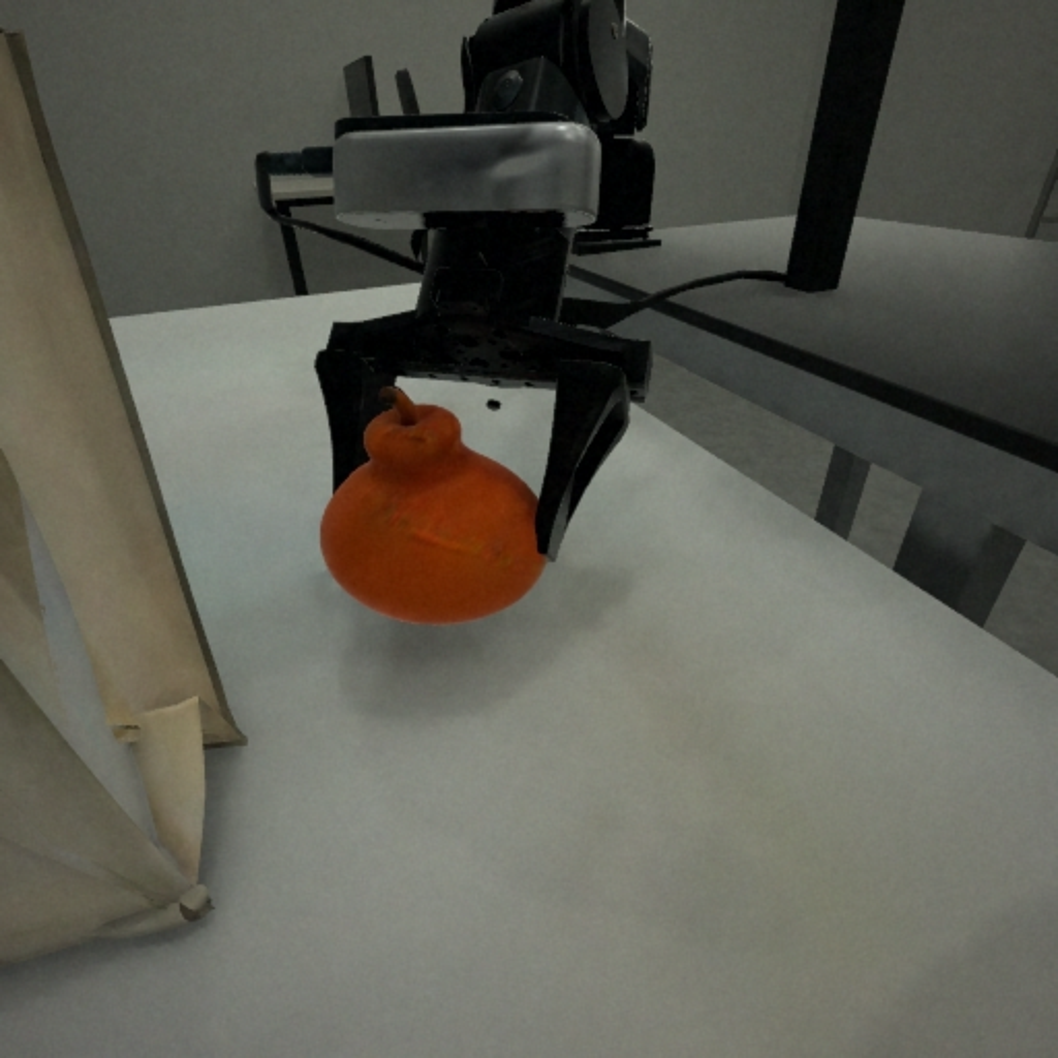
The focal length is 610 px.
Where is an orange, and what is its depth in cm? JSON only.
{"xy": [406, 517], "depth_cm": 21.2}
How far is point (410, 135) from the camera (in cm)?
19.1
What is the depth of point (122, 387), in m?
0.193
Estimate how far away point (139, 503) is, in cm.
19.9
